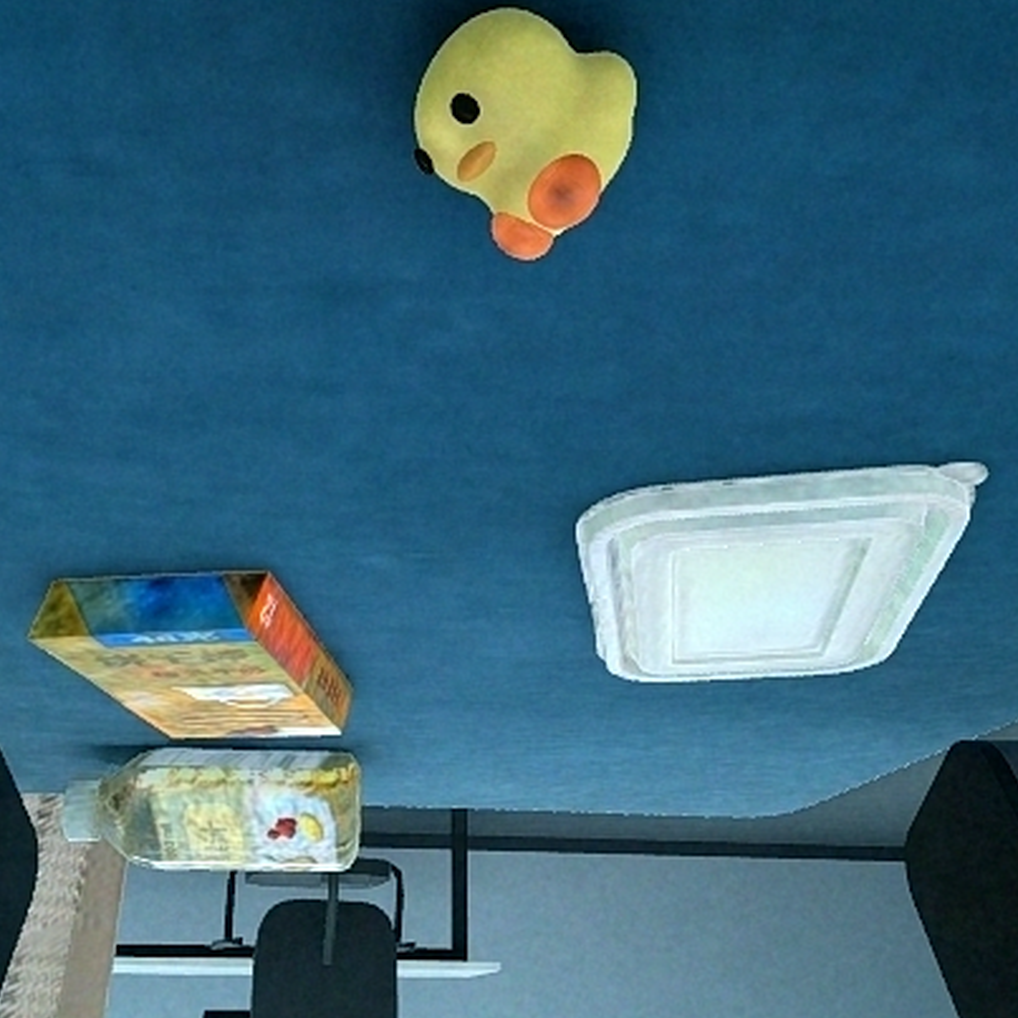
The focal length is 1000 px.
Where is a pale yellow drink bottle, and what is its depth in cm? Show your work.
Pixel: (248, 829)
Opposite edges: (96, 806), (360, 812)
Size in the image = √((360 - 96)² + (812 - 806)²) = 264 px
Real size ≈ 15.5 cm
Depth = focal length × real size / size in the image = 1000 × 15.5 / 264 = 58.7 cm
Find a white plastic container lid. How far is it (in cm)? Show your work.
Pixel: (875, 541)
Opposite edges: (588, 591), (944, 563)
Size in the image = √((944 - 588)² + (591 - 563)²) = 357 px
Real size ≈ 12.1 cm
Depth = focal length × real size / size in the image = 1000 × 12.1 / 357 = 33.9 cm
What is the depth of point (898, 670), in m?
0.471
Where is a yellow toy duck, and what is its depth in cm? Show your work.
Pixel: (536, 155)
Opposite edges: (427, 72), (608, 181)
Size in the image = √((608 - 427)² + (181 - 72)²) = 211 px
Real size ≈ 3.4 cm
Depth = focal length × real size / size in the image = 1000 × 3.4 / 211 = 16.1 cm
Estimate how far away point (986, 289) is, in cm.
22.5
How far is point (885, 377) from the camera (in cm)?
25.7
